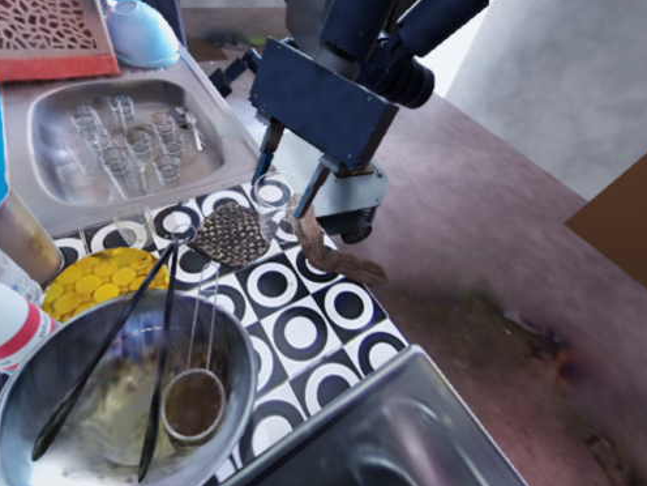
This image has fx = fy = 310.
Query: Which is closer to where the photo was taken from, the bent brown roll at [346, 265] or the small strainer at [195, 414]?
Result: small strainer
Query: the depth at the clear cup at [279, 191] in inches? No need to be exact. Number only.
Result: 18
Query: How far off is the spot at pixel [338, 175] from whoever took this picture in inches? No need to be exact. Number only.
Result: 52
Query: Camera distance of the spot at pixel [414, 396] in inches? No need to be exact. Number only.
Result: 15
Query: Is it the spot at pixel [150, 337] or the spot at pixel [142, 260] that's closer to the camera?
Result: spot at pixel [150, 337]
